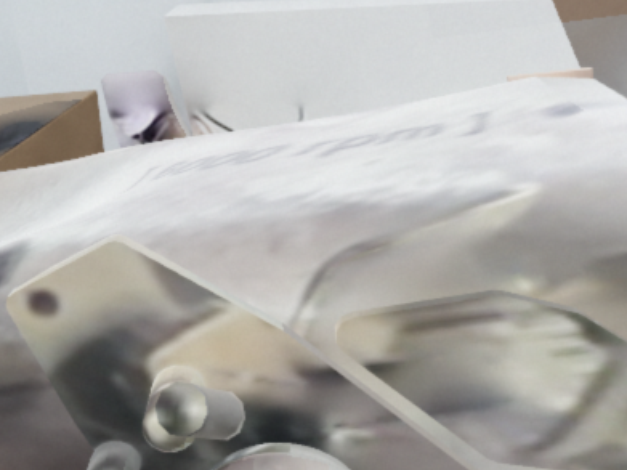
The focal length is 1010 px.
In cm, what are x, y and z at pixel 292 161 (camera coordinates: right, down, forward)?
(-0.4, -1.4, 19.3)

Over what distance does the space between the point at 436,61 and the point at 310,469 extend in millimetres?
658

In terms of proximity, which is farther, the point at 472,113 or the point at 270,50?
the point at 270,50

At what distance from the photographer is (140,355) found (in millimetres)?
137

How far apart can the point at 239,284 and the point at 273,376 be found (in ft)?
0.10

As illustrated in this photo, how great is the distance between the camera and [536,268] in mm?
165

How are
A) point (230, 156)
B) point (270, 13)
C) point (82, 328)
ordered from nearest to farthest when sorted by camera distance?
point (82, 328)
point (230, 156)
point (270, 13)

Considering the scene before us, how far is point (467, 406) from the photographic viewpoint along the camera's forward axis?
145 millimetres

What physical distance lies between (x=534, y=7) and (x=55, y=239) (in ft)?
2.11

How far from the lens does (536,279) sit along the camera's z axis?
16.5 cm

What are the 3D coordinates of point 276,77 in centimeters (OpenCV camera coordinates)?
(-2.8, -11.7, 75.5)

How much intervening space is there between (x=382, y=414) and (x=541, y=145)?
0.07 metres

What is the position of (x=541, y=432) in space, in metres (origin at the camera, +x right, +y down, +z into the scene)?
(0.033, 0.028, 0.147)

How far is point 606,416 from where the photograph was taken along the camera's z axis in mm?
146

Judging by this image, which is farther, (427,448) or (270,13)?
(270,13)

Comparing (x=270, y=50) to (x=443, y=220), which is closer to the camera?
(x=443, y=220)

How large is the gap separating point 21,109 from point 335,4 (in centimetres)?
25.5

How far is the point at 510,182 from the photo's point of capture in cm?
17.6

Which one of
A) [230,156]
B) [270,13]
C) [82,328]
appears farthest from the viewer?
[270,13]

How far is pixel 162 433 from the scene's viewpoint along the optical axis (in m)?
0.13

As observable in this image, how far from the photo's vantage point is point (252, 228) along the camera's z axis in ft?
0.56

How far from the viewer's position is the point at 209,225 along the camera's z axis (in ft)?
0.57
